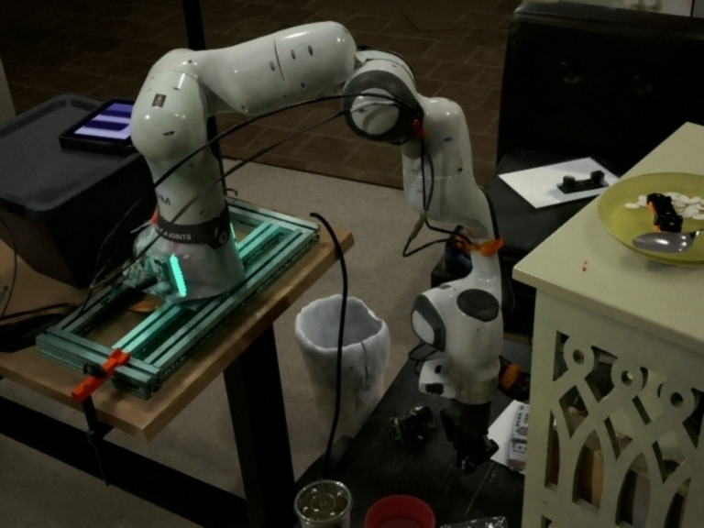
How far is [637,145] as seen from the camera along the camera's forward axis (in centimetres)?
269.4

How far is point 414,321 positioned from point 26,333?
675 millimetres

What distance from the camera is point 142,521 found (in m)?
2.283

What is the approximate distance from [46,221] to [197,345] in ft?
1.061

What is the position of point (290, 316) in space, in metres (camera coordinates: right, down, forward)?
(-0.182, 0.155, 2.898)

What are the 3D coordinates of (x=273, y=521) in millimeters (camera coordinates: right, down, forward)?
(-159, 522, 2007)

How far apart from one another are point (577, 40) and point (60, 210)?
160.2cm

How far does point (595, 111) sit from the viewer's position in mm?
2711

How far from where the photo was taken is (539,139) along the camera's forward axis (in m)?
2.814

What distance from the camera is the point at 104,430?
1597 millimetres

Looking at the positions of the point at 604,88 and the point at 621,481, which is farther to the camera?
the point at 604,88

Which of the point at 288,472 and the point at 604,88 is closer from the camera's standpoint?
the point at 288,472

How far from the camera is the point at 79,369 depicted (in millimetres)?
1642

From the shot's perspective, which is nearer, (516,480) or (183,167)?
(183,167)

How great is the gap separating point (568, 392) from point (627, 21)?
115.0cm

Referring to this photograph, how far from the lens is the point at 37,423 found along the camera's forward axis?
2.450 m

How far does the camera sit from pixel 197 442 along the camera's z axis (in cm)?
248.7
